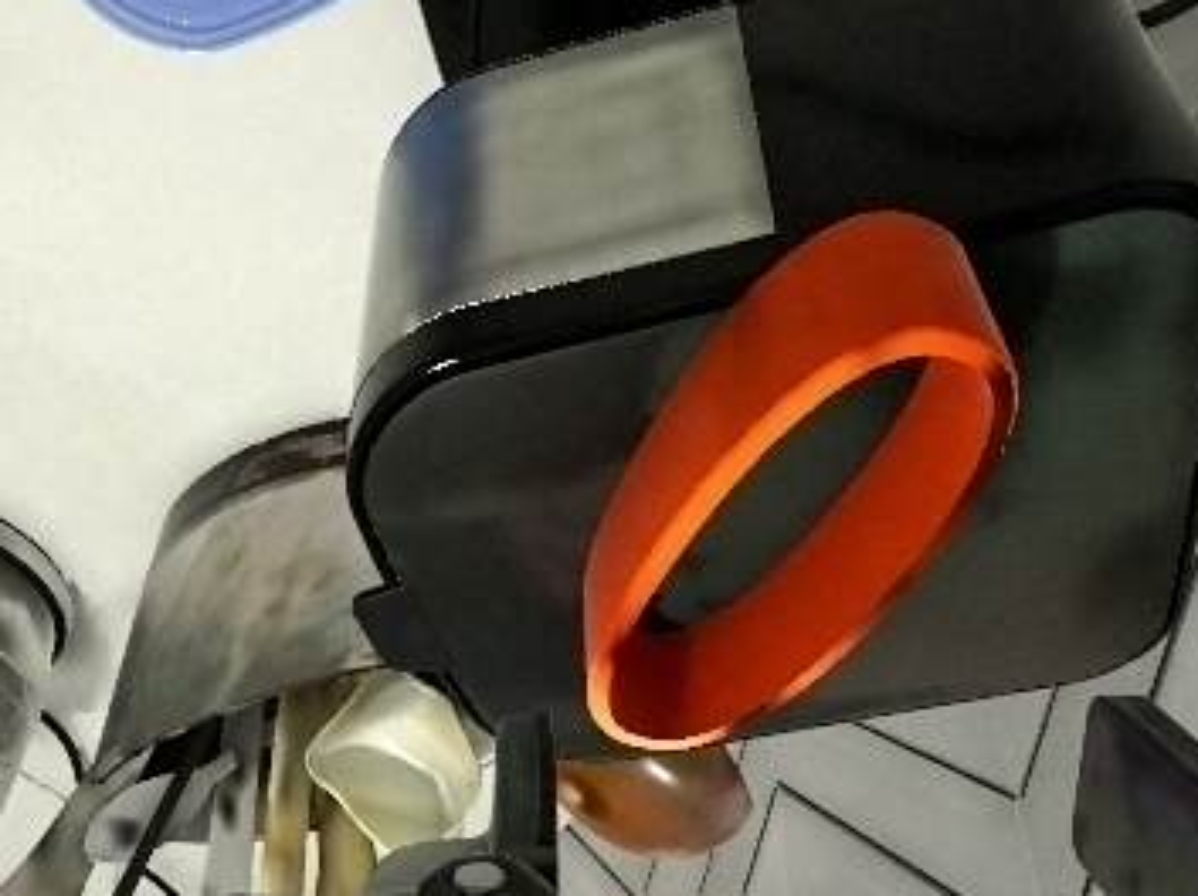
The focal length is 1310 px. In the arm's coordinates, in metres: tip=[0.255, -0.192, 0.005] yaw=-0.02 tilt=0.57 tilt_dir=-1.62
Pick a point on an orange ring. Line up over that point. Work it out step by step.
Orange ring: at (785, 324)
Where the gripper would land: (761, 450)
Error right in the image ≈ 0.004 m
Error up in the image ≈ 0.010 m
Image right, in the arm's axes = (cos(yaw), sin(yaw)) = (cos(-0.02), sin(-0.02)) = (1.000, -0.020)
Image up, in the arm's axes = (-sin(yaw), cos(yaw)) = (0.020, 1.000)
Move = error right × image right + error up × image up = 0.004 × (1.000, -0.020) + 0.010 × (0.020, 1.000) = (0.004, 0.010) m
Target = tip + move = (0.255, -0.192) + (0.004, 0.010) = (0.259, -0.182) m
Length of the move = √(0.004² + 0.010²) = 0.011 m
Lined up before the move (within 0.02 m)? 0.011 < 0.02, so yes
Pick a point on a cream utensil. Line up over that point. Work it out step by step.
Cream utensil: at (381, 785)
Where the gripper would land: (761, 450)
Error right in the image ≈ -0.103 m
Error up in the image ≈ -0.304 m
Image right, in the arm's axes = (cos(yaw), sin(yaw)) = (cos(-0.02), sin(-0.02)) = (1.000, -0.020)
Image up, in the arm's axes = (-sin(yaw), cos(yaw)) = (0.020, 1.000)
Move = error right × image right + error up × image up = -0.103 × (1.000, -0.020) + (-0.304) × (0.020, 1.000) = (-0.109, -0.302) m
Target = tip + move = (0.255, -0.192) + (-0.109, -0.302) = (0.146, -0.494) m
Length of the move = √((-0.109)² + (-0.302)²) = 0.321 m
Lined up before the move (within 0.02 m)? 0.321 ≥ 0.02, so no
